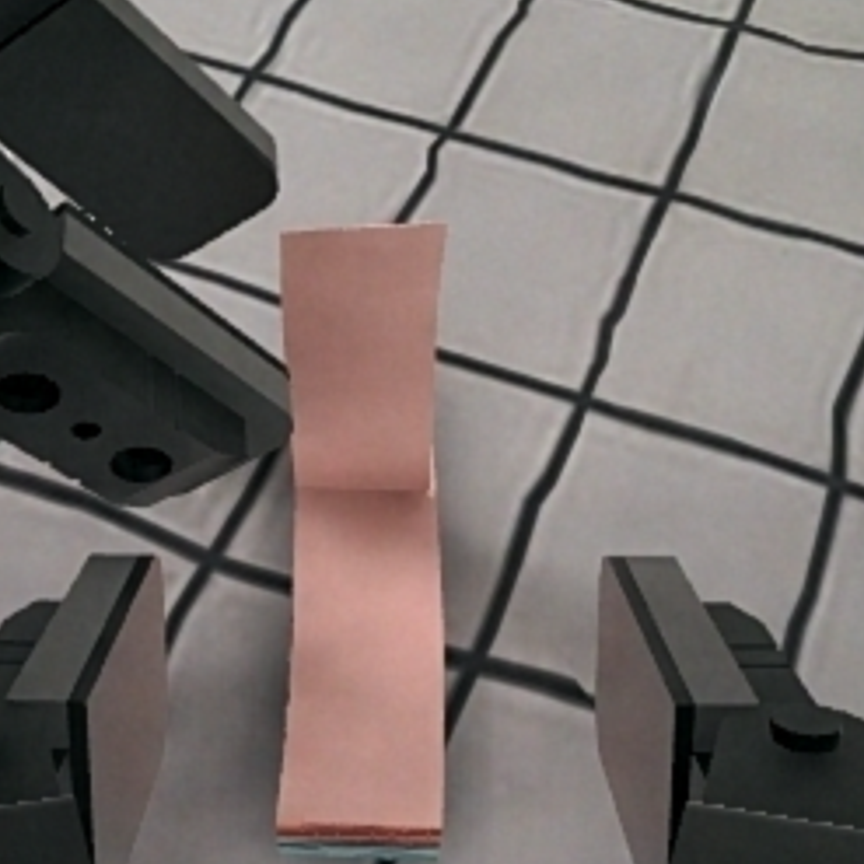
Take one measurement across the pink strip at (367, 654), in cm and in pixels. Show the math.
Physical size ≈ 1.9 cm
Endpoints: (291, 654), (444, 654)
Apparent size = 444 − 291 = 153 px
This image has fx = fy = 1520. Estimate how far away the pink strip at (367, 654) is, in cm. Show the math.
Depth = focal length × physical size / apparent size = 1520 × 1.9 / 153 = 18.9 cm
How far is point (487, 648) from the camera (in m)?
0.20
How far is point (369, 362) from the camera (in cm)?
19.3
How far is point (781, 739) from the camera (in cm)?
10.9
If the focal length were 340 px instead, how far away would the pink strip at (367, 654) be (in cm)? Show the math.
Depth = focal length × physical size / apparent size = 340 × 1.9 / 153 = 4.2 cm
